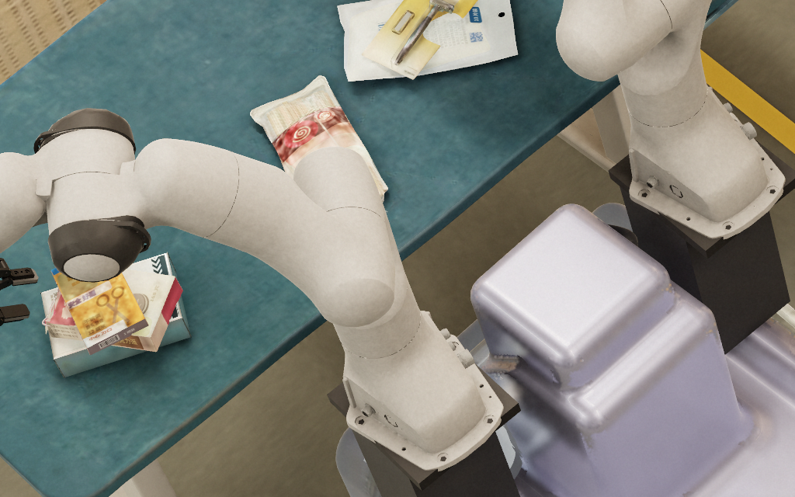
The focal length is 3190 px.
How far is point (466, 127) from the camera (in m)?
4.496
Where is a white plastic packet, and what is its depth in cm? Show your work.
Position in the image: (453, 32)
Opposite edges: (431, 41), (513, 25)
Size in pixels = √((513 − 431)² + (41 − 25)²) = 84 px
Physical size ≈ 12.1 cm
Distance from the camera = focal length × physical size / size in pixels = 3190 × 12.1 / 84 = 459.5 cm
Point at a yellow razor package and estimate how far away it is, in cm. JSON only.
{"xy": [407, 36], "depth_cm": 456.3}
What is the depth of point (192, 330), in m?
4.395
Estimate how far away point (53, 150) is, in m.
3.859
